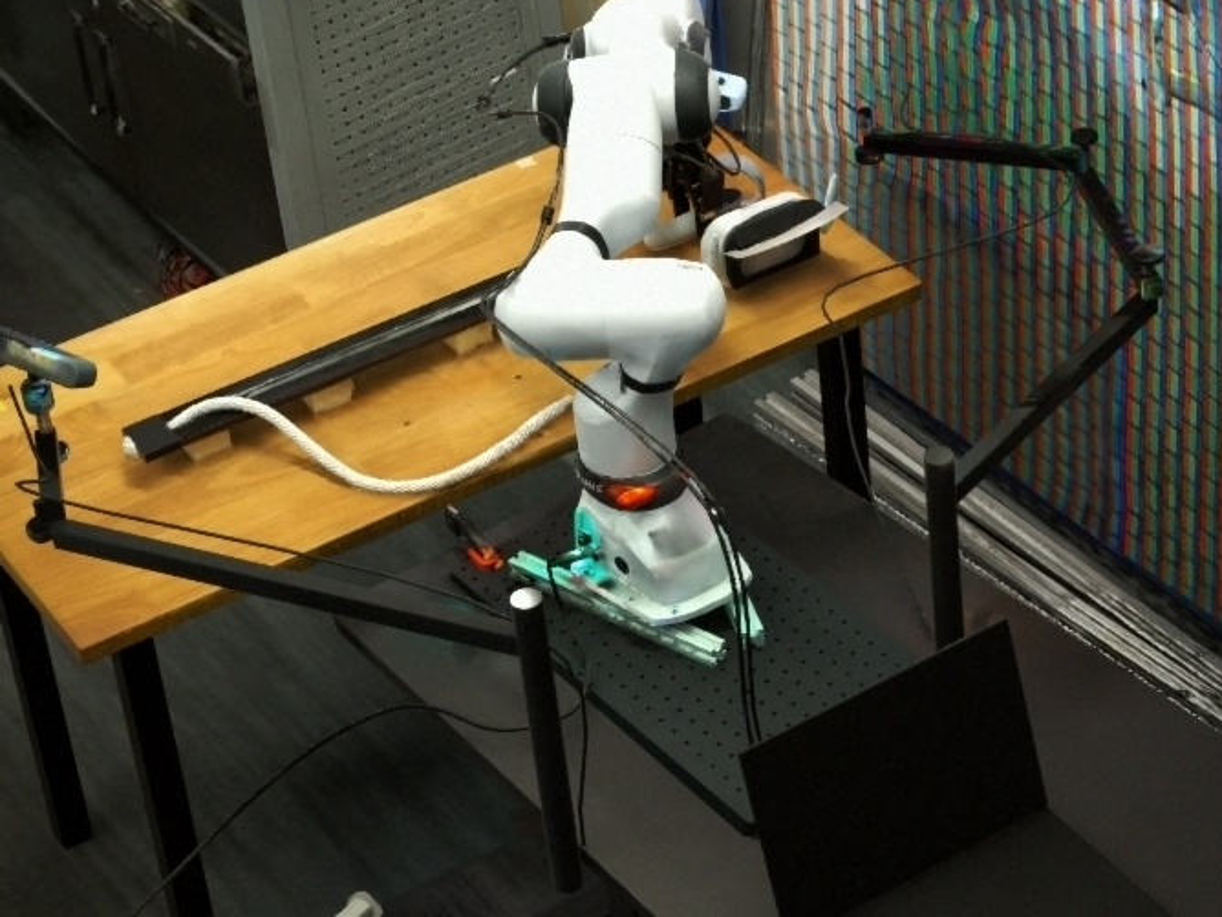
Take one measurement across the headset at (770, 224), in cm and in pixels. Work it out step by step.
Real span ~ 9.3 cm
Edges: (761, 201), (788, 266)
Span in the image = sqrt((788 - 761)**2 + (266 - 201)**2) = 70 px
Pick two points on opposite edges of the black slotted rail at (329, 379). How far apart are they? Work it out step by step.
Real span ~ 7.9 cm
Edges: (316, 347), (340, 405)
Span in the image = sqrt((340 - 316)**2 + (405 - 347)**2) = 63 px
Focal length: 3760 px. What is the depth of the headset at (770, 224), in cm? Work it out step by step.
Depth = focal length * real span / span in the image = 3760 * 9.3 / 70 = 499.5 cm
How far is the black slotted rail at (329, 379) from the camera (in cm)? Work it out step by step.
Depth = focal length * real span / span in the image = 3760 * 7.9 / 63 = 471.5 cm
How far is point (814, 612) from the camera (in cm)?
432.8
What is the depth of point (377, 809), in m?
5.233
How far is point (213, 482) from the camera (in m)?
4.653
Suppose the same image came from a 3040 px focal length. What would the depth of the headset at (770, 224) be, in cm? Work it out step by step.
Depth = focal length * real span / span in the image = 3040 * 9.3 / 70 = 403.9 cm
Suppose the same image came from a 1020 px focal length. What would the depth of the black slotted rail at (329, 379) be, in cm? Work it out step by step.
Depth = focal length * real span / span in the image = 1020 * 7.9 / 63 = 127.9 cm
